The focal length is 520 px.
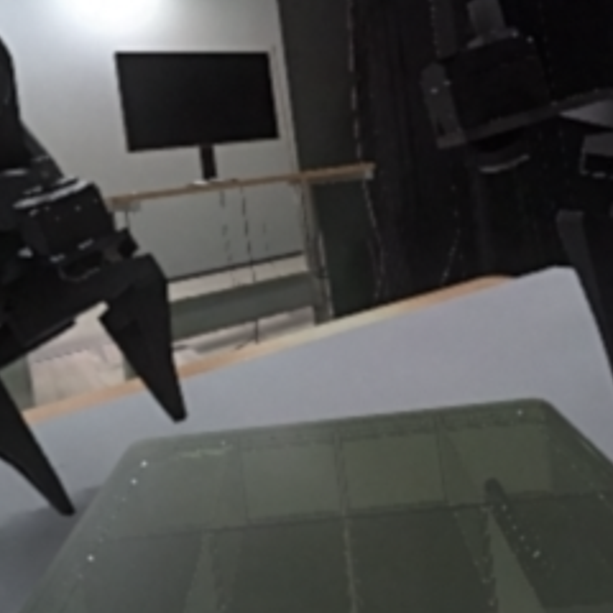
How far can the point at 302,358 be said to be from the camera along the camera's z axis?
478 millimetres

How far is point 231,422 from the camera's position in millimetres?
376

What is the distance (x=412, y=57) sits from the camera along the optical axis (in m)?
1.793

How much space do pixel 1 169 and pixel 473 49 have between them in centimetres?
23.4

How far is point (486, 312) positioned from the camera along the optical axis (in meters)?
0.542

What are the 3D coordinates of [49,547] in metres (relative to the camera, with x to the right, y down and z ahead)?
(-0.123, 0.108, 0.273)

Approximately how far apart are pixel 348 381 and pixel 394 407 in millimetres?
56

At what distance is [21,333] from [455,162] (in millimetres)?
1462

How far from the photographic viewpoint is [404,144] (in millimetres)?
1879

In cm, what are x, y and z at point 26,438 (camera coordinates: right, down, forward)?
(-11.8, 5.1, 23.1)

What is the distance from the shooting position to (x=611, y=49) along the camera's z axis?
3.996 ft

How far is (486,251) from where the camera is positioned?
1542mm

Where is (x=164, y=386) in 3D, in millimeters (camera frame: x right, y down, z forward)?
(-75, 37, 285)

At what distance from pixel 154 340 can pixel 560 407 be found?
24.6 centimetres

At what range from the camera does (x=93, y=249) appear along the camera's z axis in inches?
7.39

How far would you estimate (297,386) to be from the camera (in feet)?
1.380

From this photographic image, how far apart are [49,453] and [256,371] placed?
0.165 meters
